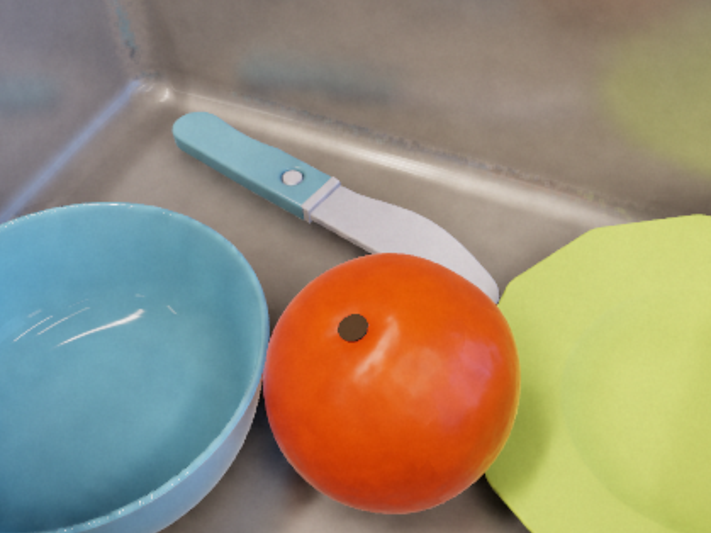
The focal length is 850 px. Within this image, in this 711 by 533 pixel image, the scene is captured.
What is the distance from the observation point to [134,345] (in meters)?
0.195

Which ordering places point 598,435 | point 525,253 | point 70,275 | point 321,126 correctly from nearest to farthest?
point 598,435 < point 70,275 < point 525,253 < point 321,126

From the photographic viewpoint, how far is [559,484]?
0.542 feet

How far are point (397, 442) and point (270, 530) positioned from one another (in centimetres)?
4.6

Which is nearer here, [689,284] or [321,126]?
[689,284]

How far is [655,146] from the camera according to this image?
205 millimetres

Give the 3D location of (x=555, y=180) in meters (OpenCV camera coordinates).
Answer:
(0.053, -0.023, 0.224)

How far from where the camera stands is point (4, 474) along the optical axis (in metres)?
0.174

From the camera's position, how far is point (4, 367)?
0.190 metres

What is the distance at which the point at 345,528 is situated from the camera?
0.170 metres

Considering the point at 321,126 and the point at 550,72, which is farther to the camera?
the point at 321,126

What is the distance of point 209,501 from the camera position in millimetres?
175

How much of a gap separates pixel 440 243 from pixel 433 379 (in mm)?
77

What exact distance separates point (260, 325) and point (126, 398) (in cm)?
4.1

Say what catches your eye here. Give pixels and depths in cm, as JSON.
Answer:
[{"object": "blue bowl", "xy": [33, 370], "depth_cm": 19.1}, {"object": "blue handled knife", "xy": [330, 196], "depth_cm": 22.5}]

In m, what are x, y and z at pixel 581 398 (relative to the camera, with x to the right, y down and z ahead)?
(0.048, 0.028, 0.181)

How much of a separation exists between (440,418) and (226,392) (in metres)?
0.060

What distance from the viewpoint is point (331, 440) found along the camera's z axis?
0.142 metres
